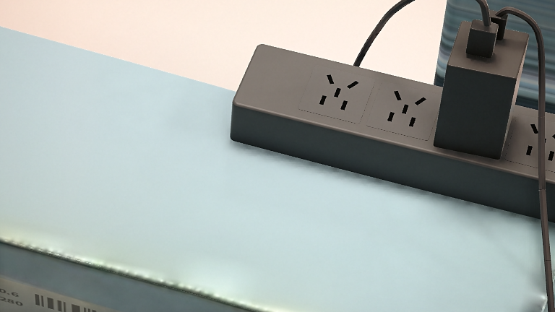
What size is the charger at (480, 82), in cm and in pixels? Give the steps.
True span ≈ 8.6 cm
Endpoints: (466, 153), (496, 10)
Span in pixels = √((496 − 466)² + (153 − 10)²) = 146 px
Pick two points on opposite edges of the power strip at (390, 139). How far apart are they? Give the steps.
True span ≈ 6.3 cm
Endpoints: (381, 179), (406, 78)
Span in pixels = √((406 − 381)² + (179 − 78)²) = 104 px
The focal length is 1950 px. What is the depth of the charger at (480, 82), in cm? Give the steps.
Distance = focal length × true span ÷ span in pixels = 1950 × 8.6 ÷ 146 = 114.9 cm
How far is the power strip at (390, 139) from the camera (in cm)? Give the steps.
Distance = focal length × true span ÷ span in pixels = 1950 × 6.3 ÷ 104 = 118.1 cm
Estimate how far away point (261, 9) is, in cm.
162.2
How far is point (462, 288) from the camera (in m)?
1.075
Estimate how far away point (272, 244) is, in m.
1.088
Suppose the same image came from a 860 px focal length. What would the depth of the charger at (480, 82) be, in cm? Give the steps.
Distance = focal length × true span ÷ span in pixels = 860 × 8.6 ÷ 146 = 50.7 cm
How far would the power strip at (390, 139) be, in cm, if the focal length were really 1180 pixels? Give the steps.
Distance = focal length × true span ÷ span in pixels = 1180 × 6.3 ÷ 104 = 71.5 cm
